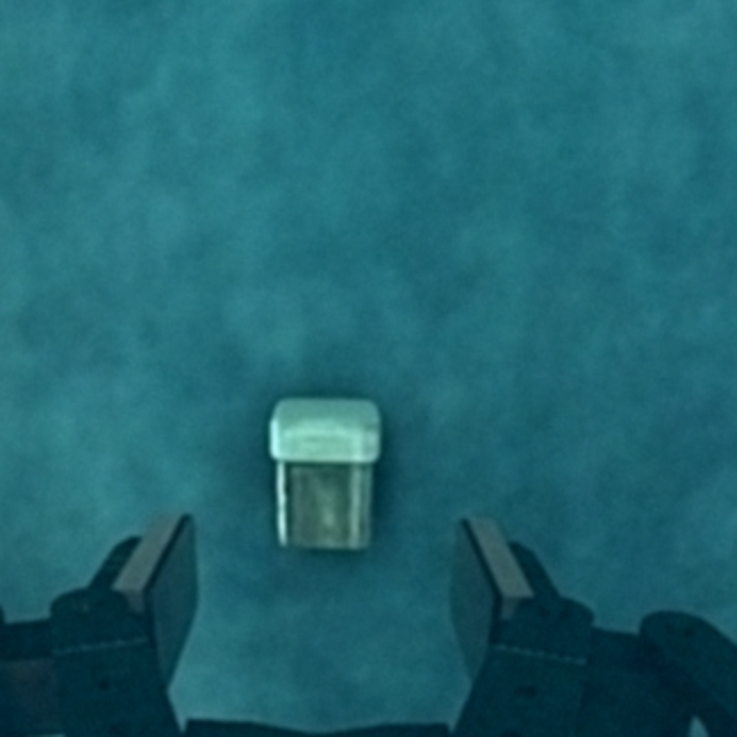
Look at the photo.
How far does the spot at pixel 701,537 lie from the point of view of this shot? 21.8 cm
Is the spot at pixel 171,442 less than 30 cm out from the lens? Yes
Tell me how far into the scene the spot at pixel 476,704 sits, measured from the camera. 7.9 cm
how far between the spot at pixel 171,442 and the spot at pixel 701,537 15.6 cm
Find the depth of the spot at pixel 28,201. 19.2 cm
